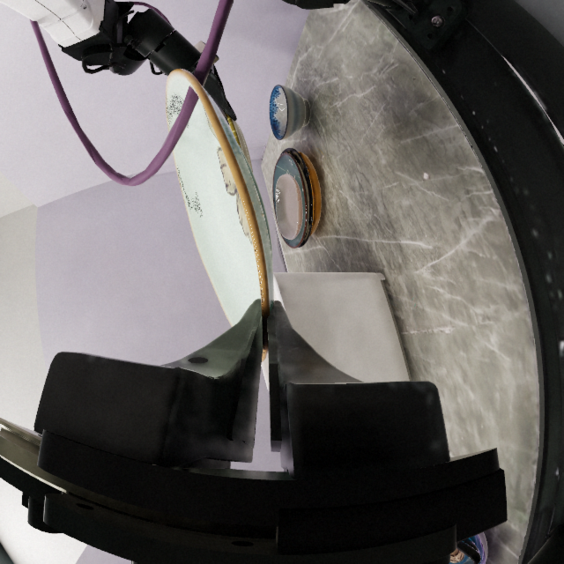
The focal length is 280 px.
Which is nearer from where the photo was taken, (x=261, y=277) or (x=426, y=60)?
(x=261, y=277)

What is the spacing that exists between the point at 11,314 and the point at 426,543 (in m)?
1.546

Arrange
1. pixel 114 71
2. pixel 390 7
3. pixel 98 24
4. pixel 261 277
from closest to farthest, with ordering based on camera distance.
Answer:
pixel 261 277 → pixel 98 24 → pixel 390 7 → pixel 114 71

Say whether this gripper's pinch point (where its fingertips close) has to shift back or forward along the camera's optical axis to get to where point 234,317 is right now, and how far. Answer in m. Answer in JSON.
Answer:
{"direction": "forward", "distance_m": 0.102}

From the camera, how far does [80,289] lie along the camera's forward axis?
744mm

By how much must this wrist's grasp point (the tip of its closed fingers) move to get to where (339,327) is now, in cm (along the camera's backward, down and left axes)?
(-21.2, 5.2, -8.0)

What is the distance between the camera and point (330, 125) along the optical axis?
0.445 meters

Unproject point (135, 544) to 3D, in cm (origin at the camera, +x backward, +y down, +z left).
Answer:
(-1.7, 2.6, 1.5)

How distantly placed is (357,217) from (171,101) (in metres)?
0.343

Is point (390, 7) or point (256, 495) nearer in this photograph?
point (256, 495)

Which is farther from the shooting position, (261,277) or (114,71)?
(114,71)

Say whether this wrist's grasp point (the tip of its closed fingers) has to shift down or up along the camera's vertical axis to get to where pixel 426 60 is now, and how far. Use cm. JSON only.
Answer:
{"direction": "up", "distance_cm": 25.6}

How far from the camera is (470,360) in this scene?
260 millimetres

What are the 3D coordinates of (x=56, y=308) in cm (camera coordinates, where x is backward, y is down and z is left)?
(-71.3, 8.7, 73.3)

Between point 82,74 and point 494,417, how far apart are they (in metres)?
0.943

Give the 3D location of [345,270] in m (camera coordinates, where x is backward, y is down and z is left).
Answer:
(-0.518, -0.022, -0.119)

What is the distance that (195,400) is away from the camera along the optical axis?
3.6 cm

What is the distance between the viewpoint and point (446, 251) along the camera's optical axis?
0.275 metres

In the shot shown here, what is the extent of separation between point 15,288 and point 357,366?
4.820ft

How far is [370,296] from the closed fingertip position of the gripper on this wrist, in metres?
0.275

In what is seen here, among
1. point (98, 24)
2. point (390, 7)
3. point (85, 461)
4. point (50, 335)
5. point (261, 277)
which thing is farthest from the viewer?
point (50, 335)

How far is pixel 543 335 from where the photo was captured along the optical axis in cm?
17.6

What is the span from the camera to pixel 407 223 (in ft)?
1.078

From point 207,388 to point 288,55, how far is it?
0.787 m

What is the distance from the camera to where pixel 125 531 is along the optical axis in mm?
17

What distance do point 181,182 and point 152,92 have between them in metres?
0.538

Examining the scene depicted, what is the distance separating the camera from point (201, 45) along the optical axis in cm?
32.2
